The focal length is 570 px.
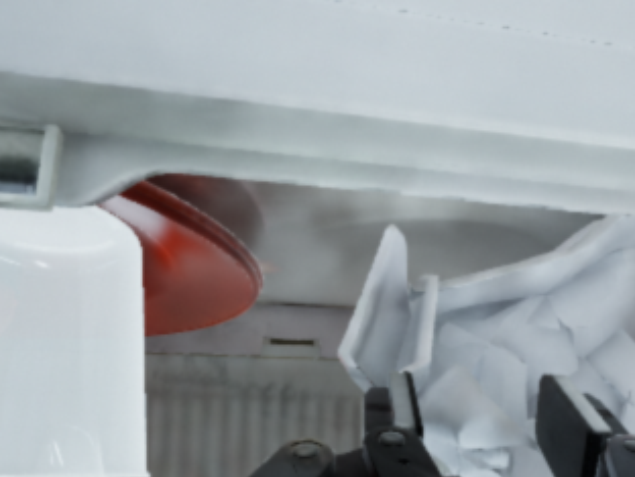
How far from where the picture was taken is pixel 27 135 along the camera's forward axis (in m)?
0.08

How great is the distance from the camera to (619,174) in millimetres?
82

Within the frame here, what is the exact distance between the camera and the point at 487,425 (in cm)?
14.3

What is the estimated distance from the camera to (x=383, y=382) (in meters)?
0.17

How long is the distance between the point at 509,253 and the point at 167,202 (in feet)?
0.54

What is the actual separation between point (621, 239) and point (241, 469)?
0.24 m

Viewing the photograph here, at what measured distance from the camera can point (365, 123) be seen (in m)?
0.07

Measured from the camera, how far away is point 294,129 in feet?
0.25

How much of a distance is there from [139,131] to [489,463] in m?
0.13

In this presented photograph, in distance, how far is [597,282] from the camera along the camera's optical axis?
0.680 ft

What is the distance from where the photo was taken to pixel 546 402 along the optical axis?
0.15m

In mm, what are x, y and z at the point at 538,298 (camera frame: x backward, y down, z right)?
(-209, 25, 85)

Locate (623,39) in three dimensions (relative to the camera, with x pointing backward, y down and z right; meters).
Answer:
(-0.081, -0.027, 0.044)

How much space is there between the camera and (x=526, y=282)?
7.57 inches

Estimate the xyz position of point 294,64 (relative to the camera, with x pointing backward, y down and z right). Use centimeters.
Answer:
(-7.2, -2.0, -0.2)
